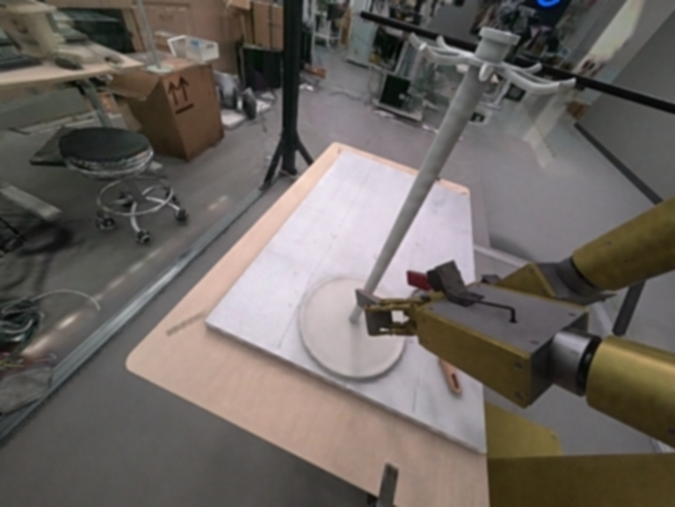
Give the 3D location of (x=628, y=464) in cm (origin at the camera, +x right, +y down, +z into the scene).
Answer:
(39.9, 28.8, 32.8)

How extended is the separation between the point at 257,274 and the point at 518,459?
2.142 feet

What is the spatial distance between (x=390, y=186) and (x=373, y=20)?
0.809 meters

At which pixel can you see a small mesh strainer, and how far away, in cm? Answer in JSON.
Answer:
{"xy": [451, 371], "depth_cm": 43.1}

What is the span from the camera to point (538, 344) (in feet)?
0.516

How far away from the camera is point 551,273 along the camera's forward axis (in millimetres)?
249

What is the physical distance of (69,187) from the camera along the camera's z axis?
54.80 inches

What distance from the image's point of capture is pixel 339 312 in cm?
47.5

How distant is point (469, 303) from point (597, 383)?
91 millimetres

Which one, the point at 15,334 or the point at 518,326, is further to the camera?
the point at 15,334

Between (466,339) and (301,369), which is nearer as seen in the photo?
(466,339)

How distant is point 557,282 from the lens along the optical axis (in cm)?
24.4

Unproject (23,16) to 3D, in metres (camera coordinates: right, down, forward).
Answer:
(-1.164, -0.877, 0.887)

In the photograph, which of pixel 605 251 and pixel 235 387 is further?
pixel 235 387

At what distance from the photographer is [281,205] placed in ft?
2.295

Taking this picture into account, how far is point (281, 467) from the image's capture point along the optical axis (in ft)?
2.559

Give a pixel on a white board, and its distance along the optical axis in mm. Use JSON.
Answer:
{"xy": [314, 253], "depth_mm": 575}

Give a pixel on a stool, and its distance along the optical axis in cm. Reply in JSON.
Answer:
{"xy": [114, 145], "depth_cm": 102.2}

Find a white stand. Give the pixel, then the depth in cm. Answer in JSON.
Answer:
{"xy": [337, 318], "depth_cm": 46.5}

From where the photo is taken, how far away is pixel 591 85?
0.859m

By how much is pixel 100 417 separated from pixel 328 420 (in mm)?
897
